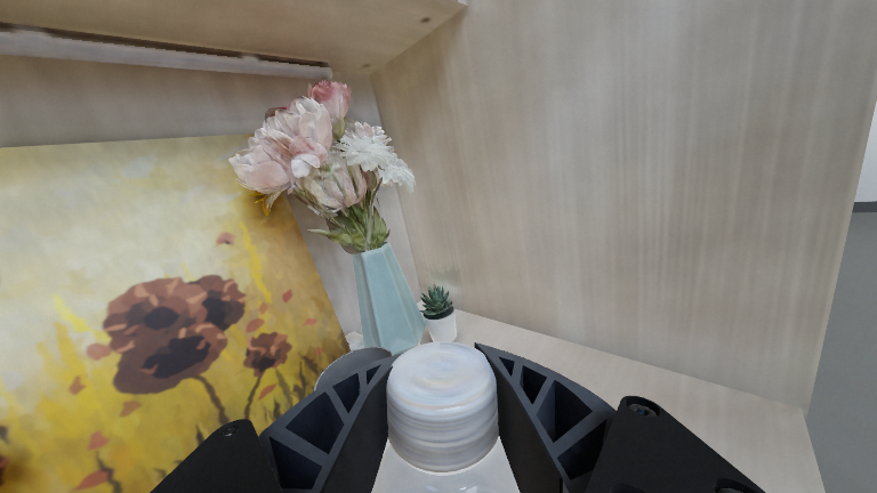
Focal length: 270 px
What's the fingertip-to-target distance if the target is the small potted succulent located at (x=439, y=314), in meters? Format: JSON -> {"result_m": 0.365}
